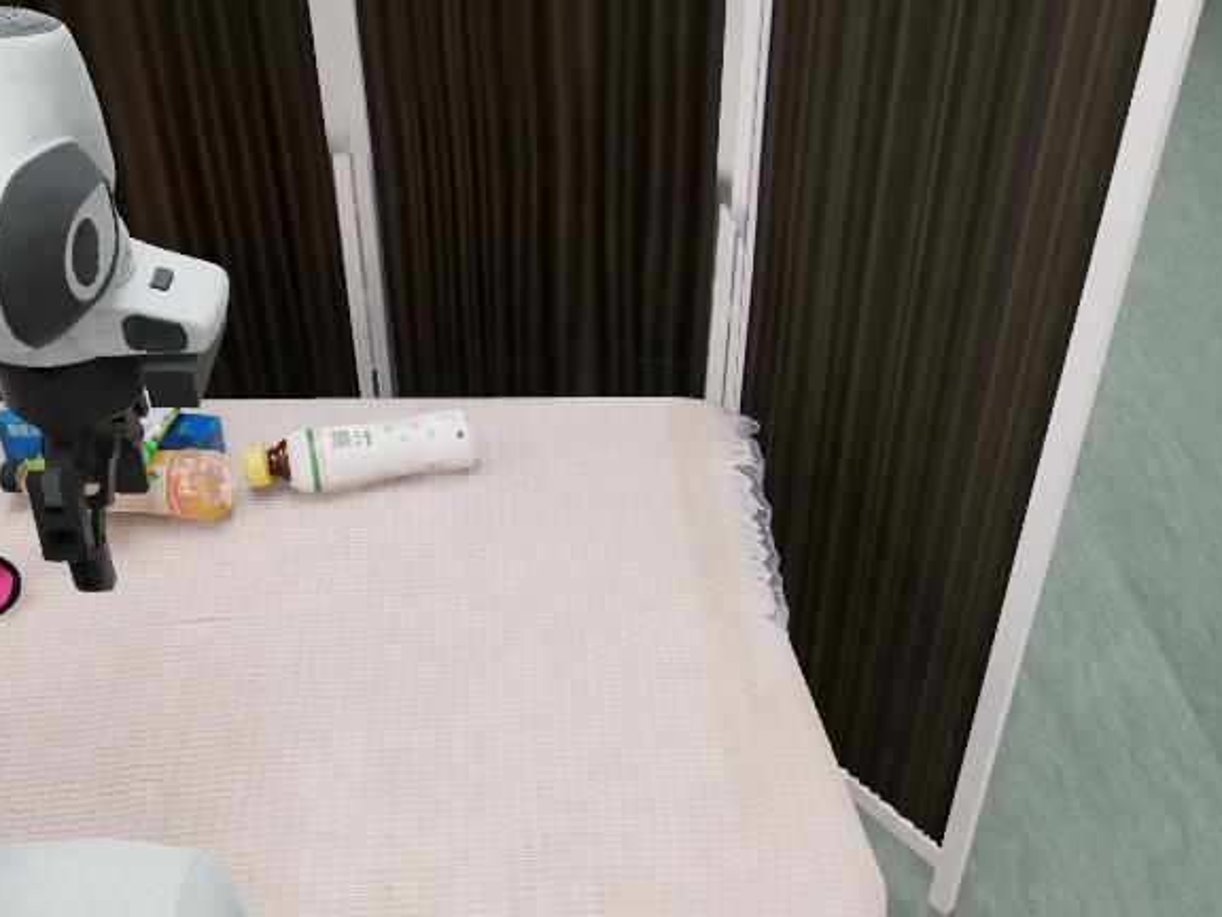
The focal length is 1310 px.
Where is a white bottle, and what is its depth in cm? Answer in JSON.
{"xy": [346, 465], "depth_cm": 132.5}
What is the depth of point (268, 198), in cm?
164.8
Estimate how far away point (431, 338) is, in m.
1.804
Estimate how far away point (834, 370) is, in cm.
155.0
